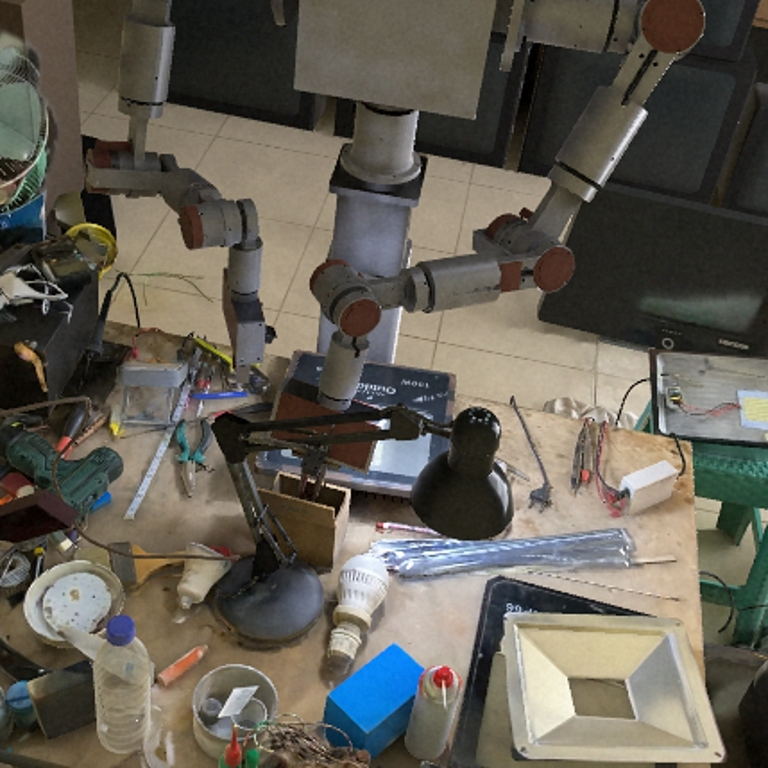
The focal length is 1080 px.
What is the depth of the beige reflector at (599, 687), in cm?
147.6
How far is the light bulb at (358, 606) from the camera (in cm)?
152.0
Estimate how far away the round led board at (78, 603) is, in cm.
145.1
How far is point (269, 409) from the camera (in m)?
1.828
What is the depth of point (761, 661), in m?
1.867
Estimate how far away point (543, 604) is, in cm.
157.9
